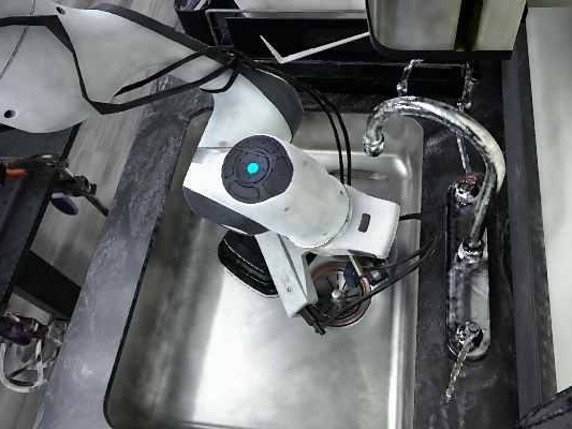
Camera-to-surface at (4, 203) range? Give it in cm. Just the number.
90.8

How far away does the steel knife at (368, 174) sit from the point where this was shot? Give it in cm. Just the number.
96.5

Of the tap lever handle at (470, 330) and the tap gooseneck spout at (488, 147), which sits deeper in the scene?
tap lever handle

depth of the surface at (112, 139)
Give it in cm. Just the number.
208.1

